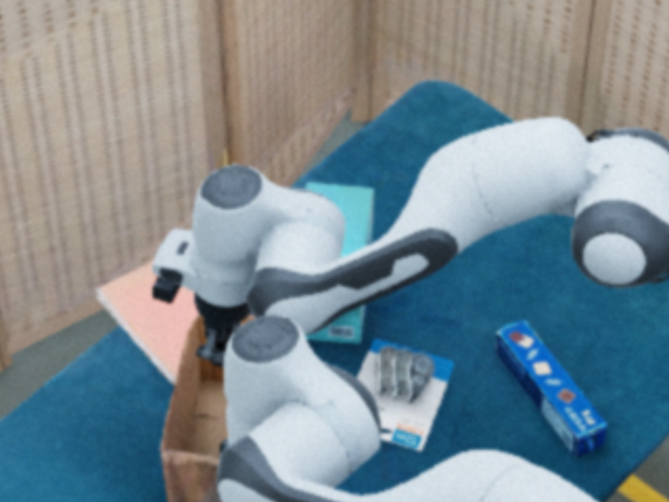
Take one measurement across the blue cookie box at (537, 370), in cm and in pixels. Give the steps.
Physical span ≈ 22.1 cm
Endpoints: (504, 326), (597, 449)
Span in pixels = √((597 − 504)² + (449 − 326)²) = 154 px
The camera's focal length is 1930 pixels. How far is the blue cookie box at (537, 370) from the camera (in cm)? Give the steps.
Distance from the camera = focal length × physical span / span in pixels = 1930 × 22.1 / 154 = 277.0 cm
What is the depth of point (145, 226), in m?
3.58
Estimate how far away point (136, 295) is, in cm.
279.1
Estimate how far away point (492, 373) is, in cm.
272.0
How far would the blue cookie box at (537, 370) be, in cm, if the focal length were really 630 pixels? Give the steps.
Distance from the camera = focal length × physical span / span in pixels = 630 × 22.1 / 154 = 90.4 cm
